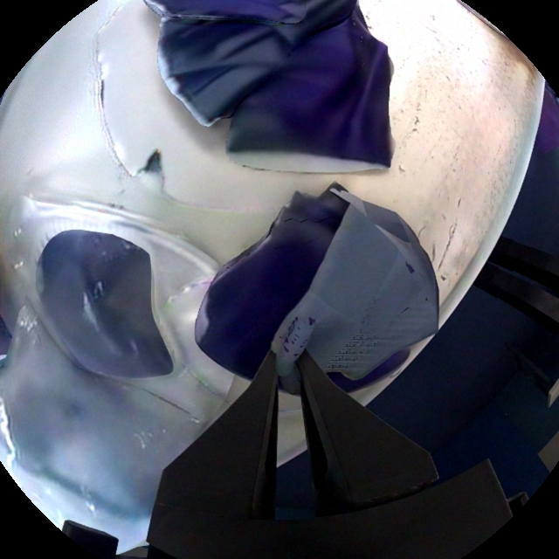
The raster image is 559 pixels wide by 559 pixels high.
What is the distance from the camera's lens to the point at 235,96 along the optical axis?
0.451ft

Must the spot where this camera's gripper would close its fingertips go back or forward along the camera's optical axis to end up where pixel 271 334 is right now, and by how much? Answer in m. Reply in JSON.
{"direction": "forward", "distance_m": 0.087}

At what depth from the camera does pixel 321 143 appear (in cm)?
17.5

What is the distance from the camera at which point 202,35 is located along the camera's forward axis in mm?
106

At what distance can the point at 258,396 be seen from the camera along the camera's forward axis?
6.2 cm

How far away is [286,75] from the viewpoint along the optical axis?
0.433 feet

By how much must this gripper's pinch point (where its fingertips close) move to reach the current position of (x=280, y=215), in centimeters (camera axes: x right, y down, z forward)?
(-0.3, -8.8, 7.3)

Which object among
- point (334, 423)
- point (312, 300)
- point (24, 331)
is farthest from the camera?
point (24, 331)

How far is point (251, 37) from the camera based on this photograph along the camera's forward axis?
4.27 inches

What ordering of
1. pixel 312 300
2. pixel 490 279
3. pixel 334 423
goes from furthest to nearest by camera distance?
1. pixel 490 279
2. pixel 312 300
3. pixel 334 423

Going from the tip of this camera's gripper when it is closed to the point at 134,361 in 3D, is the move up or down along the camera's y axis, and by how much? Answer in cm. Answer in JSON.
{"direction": "down", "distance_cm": 5.7}

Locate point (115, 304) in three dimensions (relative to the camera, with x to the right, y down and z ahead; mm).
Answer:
(-162, 25, 186)

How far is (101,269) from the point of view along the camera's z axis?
0.179 metres

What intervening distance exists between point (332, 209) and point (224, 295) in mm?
113

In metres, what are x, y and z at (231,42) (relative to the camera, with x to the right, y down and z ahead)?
(-0.039, -0.191, 0.111)

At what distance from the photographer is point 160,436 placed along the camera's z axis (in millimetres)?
221

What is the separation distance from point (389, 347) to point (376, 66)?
0.934 ft

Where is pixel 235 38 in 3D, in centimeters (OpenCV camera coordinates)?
(-3.5, -19.3, 10.9)

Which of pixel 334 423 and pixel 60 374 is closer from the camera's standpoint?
pixel 334 423

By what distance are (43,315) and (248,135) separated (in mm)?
378

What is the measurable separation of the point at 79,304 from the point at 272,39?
310 mm

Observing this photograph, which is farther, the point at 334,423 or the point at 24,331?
the point at 24,331

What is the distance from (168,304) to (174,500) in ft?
0.694

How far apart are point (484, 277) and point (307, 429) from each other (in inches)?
24.51

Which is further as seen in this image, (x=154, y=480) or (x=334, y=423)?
(x=154, y=480)

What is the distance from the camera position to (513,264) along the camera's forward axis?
0.377m

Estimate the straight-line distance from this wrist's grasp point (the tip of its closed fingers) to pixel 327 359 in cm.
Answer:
2.5
